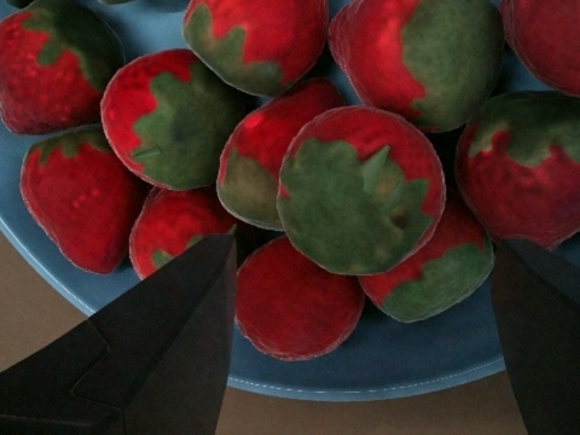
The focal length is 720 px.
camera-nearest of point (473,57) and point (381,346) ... Point (473,57).
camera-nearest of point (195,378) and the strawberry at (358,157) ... Point (195,378).
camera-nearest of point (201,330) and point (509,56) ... Point (201,330).
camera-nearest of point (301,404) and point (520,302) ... Point (520,302).
